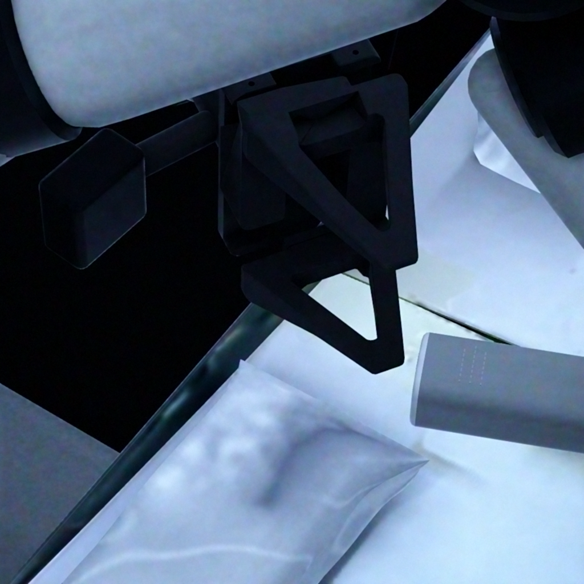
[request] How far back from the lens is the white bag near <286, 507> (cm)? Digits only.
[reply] 92
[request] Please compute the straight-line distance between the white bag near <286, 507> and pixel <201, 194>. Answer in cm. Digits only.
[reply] 123
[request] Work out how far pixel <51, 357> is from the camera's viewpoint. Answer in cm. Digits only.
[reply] 201
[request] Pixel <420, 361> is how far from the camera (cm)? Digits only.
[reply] 76
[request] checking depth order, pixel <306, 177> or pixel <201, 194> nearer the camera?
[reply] pixel <306, 177>
